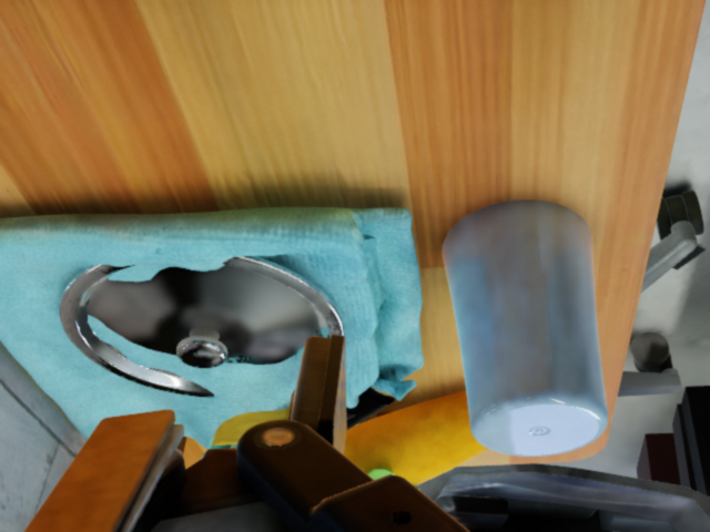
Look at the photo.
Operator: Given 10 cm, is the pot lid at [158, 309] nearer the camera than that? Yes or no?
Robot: no
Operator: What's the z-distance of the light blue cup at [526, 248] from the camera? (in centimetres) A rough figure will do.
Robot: Close to 25 cm.
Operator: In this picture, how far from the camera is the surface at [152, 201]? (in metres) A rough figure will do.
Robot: The camera is 0.26 m from the surface at [152, 201].
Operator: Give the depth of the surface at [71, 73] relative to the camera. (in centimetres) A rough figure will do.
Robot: The surface at [71, 73] sits about 22 cm away.
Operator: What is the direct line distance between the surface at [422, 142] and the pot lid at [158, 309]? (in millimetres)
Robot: Best guess: 109 mm.
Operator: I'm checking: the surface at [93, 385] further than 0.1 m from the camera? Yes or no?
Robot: yes
